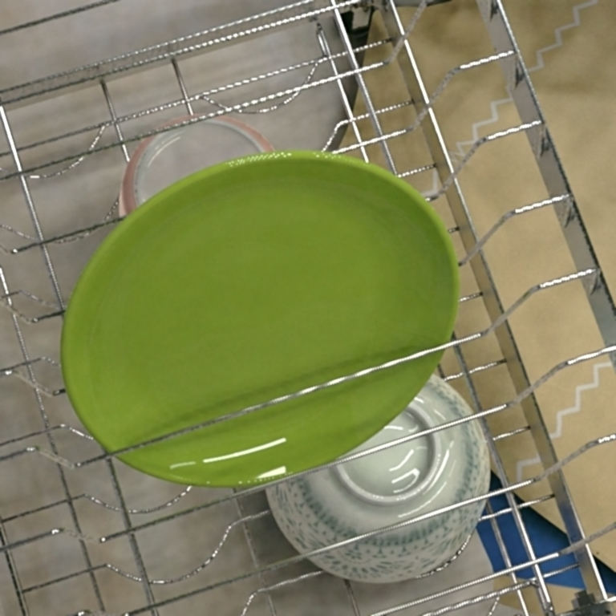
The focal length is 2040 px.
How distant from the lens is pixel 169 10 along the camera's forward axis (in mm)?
1173

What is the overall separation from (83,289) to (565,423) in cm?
44.2

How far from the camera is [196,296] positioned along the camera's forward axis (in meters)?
0.753

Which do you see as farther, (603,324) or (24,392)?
(24,392)

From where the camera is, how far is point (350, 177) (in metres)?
0.730

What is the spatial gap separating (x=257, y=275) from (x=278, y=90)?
0.423m

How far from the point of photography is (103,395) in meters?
0.759

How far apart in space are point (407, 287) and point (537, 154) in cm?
7.4

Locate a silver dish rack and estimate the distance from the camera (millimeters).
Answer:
(564,200), 772 millimeters

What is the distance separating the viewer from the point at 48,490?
110.0 cm

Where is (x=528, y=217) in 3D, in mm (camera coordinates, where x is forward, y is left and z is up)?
(1131, -122, 50)

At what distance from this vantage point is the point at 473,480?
1.021 meters

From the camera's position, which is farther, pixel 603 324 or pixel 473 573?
pixel 473 573

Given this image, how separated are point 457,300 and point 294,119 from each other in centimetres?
40.8

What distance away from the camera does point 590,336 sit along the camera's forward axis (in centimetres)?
111.4

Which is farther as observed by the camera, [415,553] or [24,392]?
[24,392]

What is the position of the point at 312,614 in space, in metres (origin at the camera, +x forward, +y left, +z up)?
(1.089, -0.002, -0.164)

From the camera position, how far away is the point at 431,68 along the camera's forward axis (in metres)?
1.146
